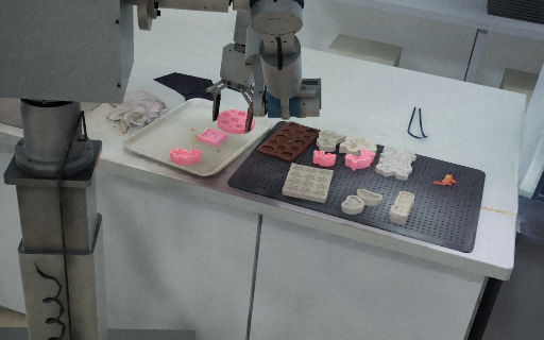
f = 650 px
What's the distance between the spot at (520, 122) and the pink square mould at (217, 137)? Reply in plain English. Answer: Straight line: 0.99 metres.
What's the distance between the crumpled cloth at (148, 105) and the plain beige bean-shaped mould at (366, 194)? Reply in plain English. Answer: Straight line: 0.67 metres.
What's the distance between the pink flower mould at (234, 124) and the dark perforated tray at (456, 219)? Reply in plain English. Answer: Straight line: 0.60 metres.
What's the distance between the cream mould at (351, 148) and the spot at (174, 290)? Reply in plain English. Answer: Straight line: 0.64 metres.
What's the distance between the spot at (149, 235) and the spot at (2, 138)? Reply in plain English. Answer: Straight line: 0.46 metres.
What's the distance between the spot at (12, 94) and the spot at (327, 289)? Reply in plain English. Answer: Straight line: 0.95 metres.
